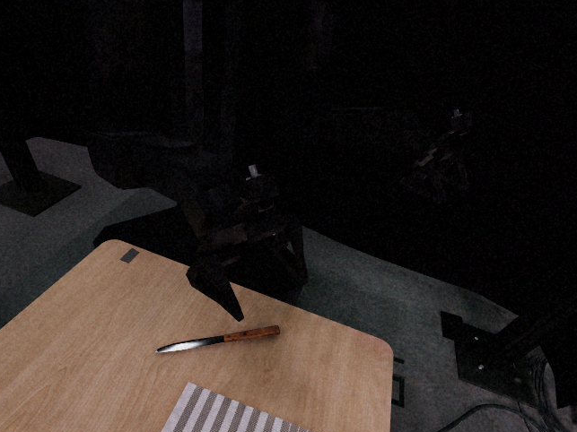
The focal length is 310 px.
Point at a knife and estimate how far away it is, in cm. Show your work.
Position in the image: (275, 331)
Opposite edges: (158, 349), (279, 329)
Size in pixels = √((279 − 158)² + (349 − 329)²) = 123 px
Real size ≈ 19.9 cm
Distance = focal length × real size / size in pixels = 310 × 19.9 / 123 = 50.2 cm
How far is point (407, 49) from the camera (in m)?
0.880
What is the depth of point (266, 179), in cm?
30.3
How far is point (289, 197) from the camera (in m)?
1.387
